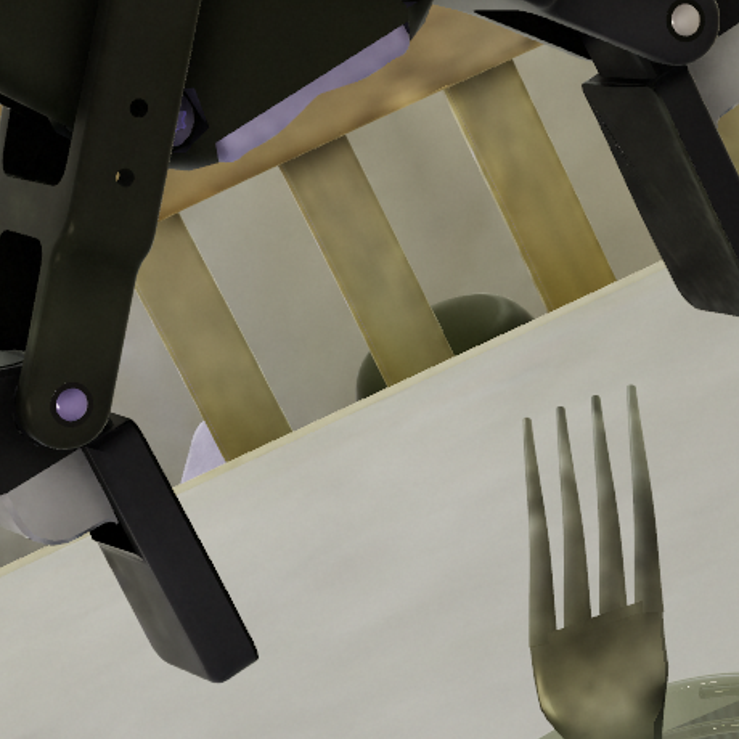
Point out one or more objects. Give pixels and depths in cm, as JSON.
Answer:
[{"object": "metal utensil", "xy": [598, 678], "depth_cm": 56.2}]

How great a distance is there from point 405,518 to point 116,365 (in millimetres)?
582

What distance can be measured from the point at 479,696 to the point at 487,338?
2.811 ft

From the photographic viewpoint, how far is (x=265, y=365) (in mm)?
2019

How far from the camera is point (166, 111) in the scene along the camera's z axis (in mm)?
468

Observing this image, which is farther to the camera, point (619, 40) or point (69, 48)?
point (619, 40)

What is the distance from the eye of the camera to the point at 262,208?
1991 millimetres

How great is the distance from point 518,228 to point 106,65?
0.80 meters

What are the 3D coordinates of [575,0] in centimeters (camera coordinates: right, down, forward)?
(2.8, -4.9, 49.5)

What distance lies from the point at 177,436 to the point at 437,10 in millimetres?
810

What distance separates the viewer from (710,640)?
900mm

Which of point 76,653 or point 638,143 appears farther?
point 76,653

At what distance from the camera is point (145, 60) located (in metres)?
0.47

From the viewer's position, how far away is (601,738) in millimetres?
563

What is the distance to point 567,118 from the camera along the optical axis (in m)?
1.99

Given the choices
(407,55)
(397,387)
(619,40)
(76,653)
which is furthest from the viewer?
(407,55)

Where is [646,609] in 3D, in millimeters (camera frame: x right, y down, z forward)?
(42, 36, 562)

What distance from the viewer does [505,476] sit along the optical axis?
3.438ft
